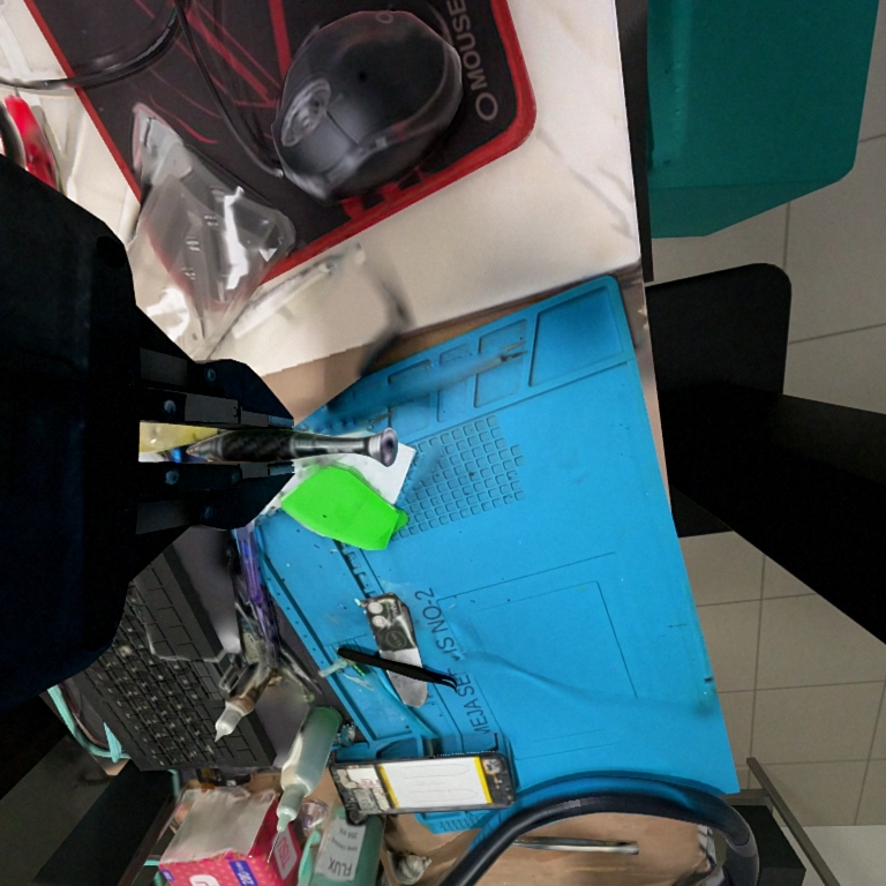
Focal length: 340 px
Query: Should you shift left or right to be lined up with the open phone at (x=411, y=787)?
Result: Right
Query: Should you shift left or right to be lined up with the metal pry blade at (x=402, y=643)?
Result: Right
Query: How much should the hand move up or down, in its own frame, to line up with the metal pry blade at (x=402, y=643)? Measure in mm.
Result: Down: 159 mm
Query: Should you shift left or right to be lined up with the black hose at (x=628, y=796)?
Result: Right
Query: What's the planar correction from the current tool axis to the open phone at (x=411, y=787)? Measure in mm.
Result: Right: 43 mm / down: 314 mm
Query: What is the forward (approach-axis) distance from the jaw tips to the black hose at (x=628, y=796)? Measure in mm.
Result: 155 mm
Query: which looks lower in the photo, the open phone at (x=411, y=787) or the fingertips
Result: The open phone at (x=411, y=787)
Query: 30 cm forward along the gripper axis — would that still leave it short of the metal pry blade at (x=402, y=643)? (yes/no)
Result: No
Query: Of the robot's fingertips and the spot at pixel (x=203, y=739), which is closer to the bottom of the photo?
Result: The spot at pixel (x=203, y=739)
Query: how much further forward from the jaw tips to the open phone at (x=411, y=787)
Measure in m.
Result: 0.169 m
